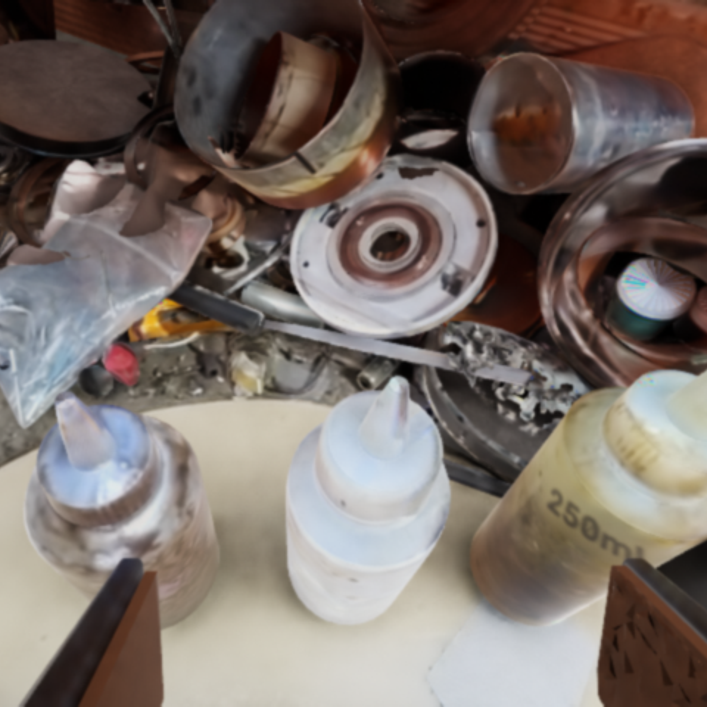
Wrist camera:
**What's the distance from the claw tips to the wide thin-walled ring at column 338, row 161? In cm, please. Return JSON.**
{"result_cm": 22.9}

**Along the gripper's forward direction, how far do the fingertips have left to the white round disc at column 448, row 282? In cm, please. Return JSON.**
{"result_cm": 18.7}

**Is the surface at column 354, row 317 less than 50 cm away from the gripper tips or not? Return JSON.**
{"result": true}

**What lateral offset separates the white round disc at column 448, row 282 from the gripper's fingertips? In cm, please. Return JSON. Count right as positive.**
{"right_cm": 5.7}

